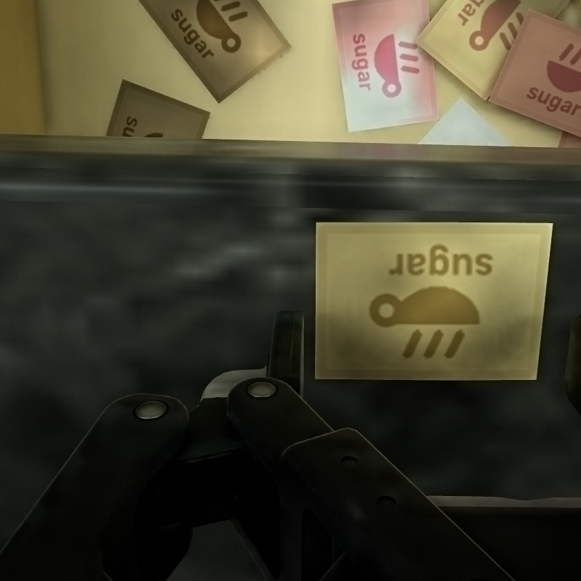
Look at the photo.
How far the fingers are from the brown packet at pixel [186, 7]?
A) 20 centimetres
B) 9 centimetres

A

Align with the spot at pixel [463, 1]: left or right?
A) left
B) right

B

To line the tool tip up with the sugar packets at pixel [516, 17], do you move up or down in the image?
A) down
B) up

B

how about the spot at pixel [463, 1], up or down from the tool axis in the gripper cam?
A) up
B) down

A

Is the gripper currently to the right of the sugar packets at pixel [516, 17], so that it must move left?
A) Yes
B) No

B

The sugar packets at pixel [516, 17] — how far ahead of the fingertips along the approach axis?
A) 6 centimetres
B) 15 centimetres
C) 9 centimetres

B

What is the projected distance from the fingertips to the spot at pixel [367, 37] along the approach direction?
A) 48 centimetres
B) 85 centimetres
C) 16 centimetres
D) 28 centimetres

C

